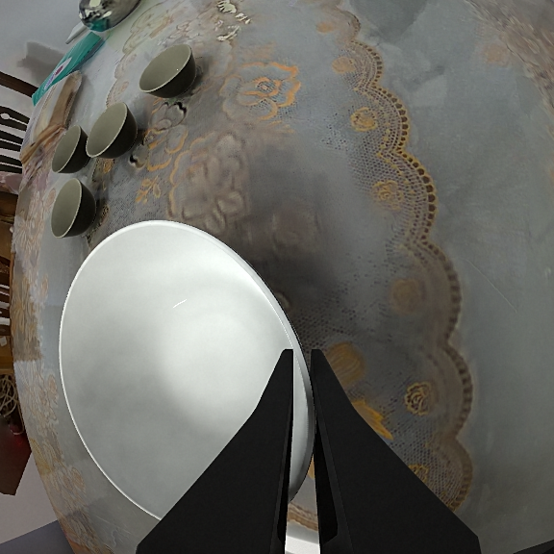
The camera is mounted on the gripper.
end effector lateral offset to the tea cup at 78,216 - Left 20 cm.
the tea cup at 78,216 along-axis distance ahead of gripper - 14 cm.
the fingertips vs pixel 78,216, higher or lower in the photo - Lower.
